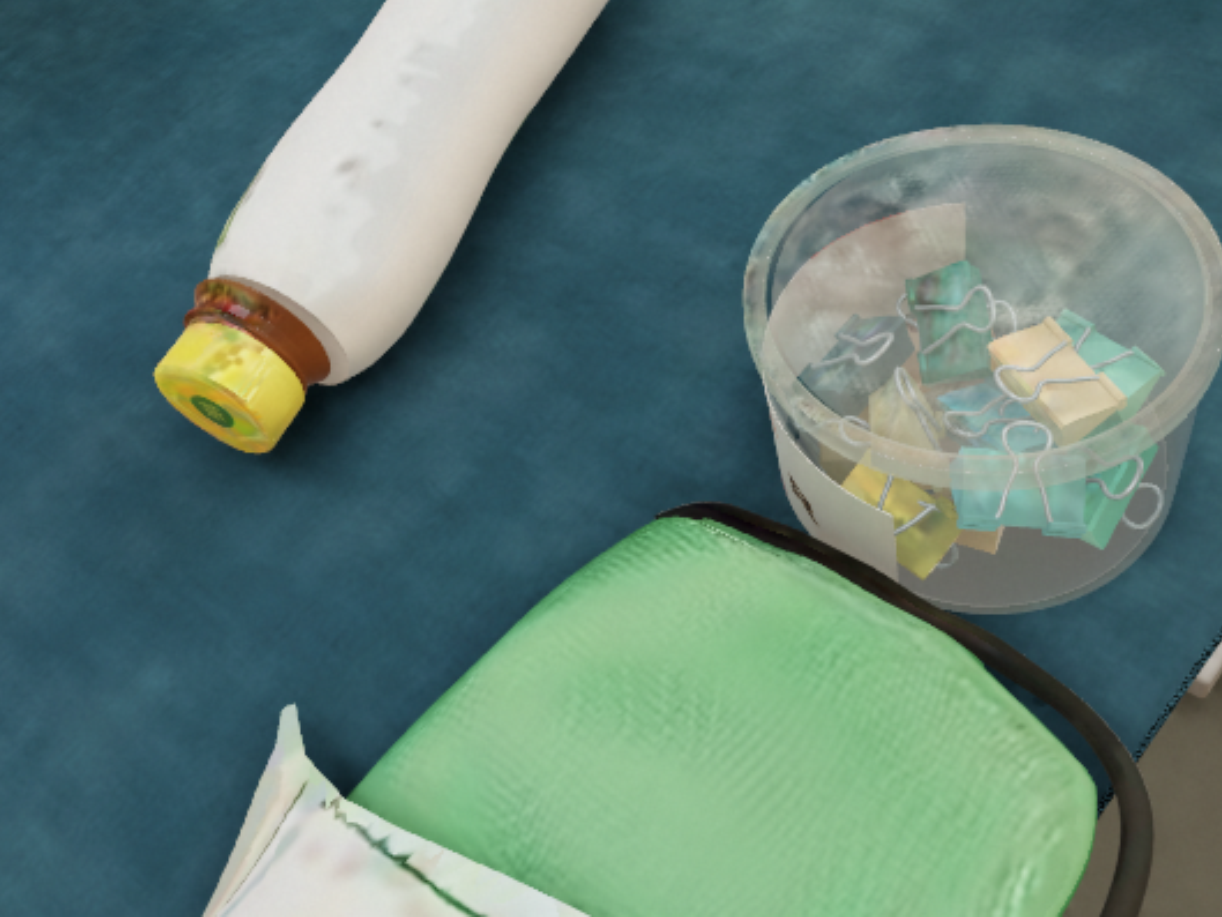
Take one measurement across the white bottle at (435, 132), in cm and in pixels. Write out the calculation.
True size: about 5.7 cm
Endpoints: (335, 71), (494, 168)
Apparent size = sqrt((494 - 335)^2 + (168 - 71)^2) = 186 px
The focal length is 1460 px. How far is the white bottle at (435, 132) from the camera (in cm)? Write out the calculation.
Depth = focal length * true size / apparent size = 1460 * 5.7 / 186 = 44.7 cm
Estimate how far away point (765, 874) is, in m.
0.315
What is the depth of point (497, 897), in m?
0.301
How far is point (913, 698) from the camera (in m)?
0.328
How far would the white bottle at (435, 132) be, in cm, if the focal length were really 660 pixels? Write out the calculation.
Depth = focal length * true size / apparent size = 660 * 5.7 / 186 = 20.2 cm
